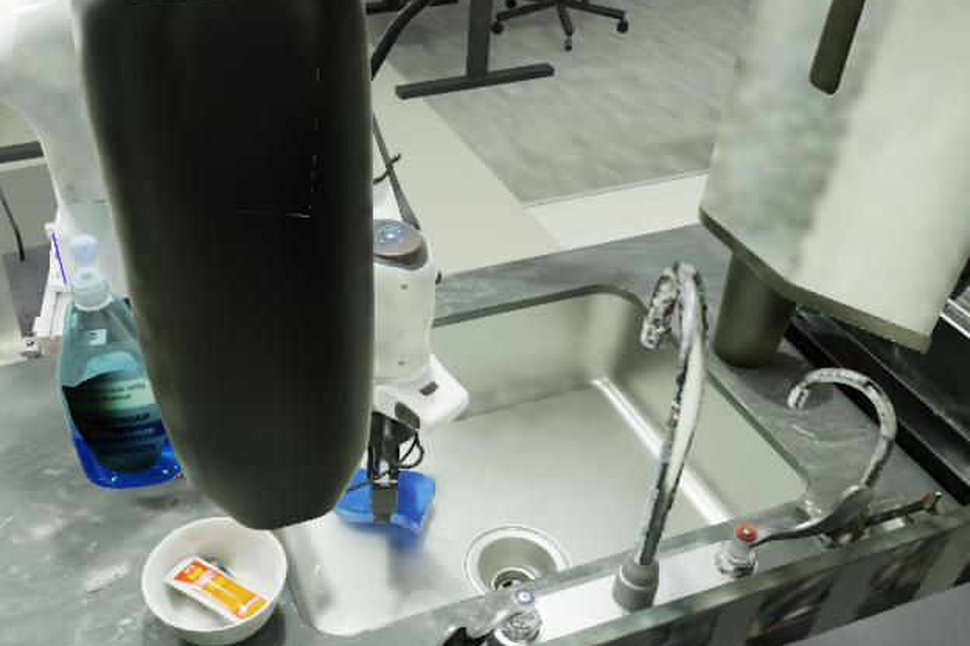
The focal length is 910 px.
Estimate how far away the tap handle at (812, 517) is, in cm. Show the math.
True span ≈ 12.2 cm
Edges: (729, 546), (873, 497)
Span in pixels = √((873 − 729)² + (546 − 497)²) = 152 px
Distance from the camera = focal length × true span ÷ span in pixels = 910 × 12.2 ÷ 152 = 73.0 cm
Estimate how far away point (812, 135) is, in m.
0.532
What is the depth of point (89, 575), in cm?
81.5
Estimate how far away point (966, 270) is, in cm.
51.2
